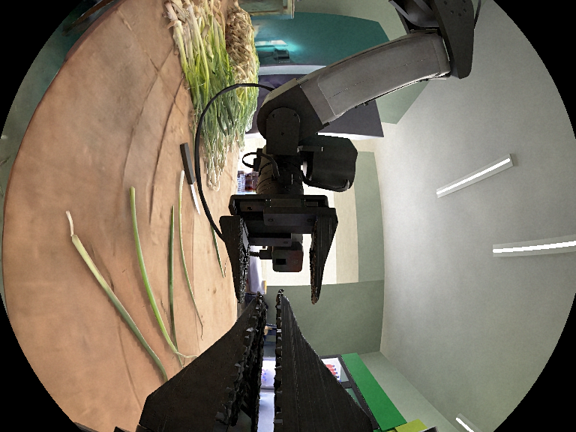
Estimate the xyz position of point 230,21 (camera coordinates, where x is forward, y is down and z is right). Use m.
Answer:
(0.483, -0.704, -0.207)

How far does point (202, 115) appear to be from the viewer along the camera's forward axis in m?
0.227

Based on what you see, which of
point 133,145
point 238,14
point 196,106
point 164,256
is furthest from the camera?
point 238,14

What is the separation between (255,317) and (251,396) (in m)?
0.040

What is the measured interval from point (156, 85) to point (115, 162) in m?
0.161

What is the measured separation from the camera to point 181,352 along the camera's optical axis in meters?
0.309

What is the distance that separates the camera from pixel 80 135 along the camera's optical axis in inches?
4.92

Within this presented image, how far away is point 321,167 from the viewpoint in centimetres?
25.3

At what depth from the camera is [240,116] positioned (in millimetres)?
740

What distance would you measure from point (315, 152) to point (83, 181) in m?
0.280

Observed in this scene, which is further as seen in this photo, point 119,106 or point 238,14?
point 238,14

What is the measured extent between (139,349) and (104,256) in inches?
6.01

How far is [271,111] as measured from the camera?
19.5cm

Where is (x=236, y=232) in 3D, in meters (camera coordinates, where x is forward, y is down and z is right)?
(0.183, 0.015, -0.047)

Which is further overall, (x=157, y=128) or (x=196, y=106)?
(x=196, y=106)

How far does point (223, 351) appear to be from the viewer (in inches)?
2.06

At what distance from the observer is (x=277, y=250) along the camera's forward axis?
0.262 meters

